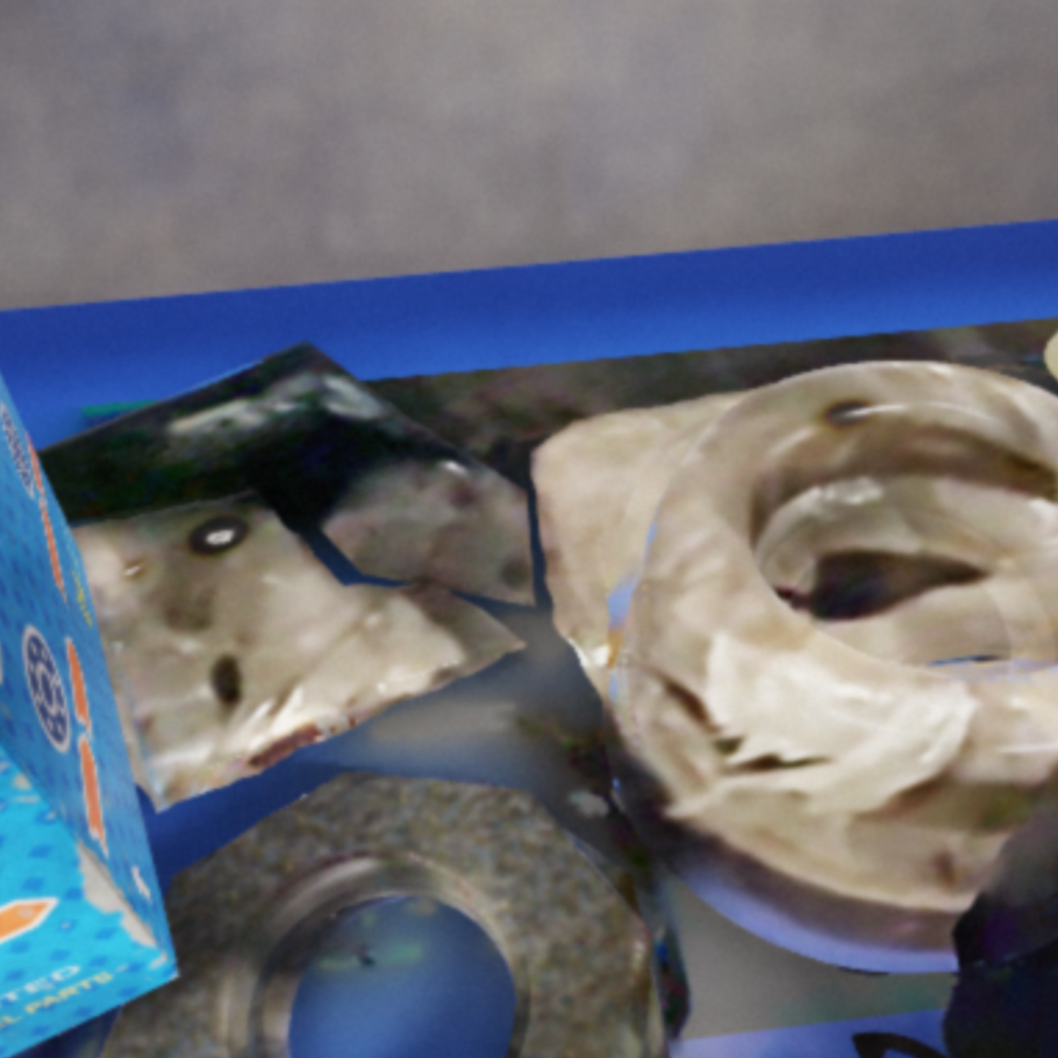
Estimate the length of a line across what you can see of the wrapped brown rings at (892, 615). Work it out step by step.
Actual span ≈ 14.7 cm
Opposite edges: (841, 366), (965, 969)
Span in the image = √((965 − 841)² + (969 − 366)²) = 616 px
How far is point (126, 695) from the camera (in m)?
0.289
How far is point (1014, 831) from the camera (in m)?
0.200
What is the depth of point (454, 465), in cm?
35.2
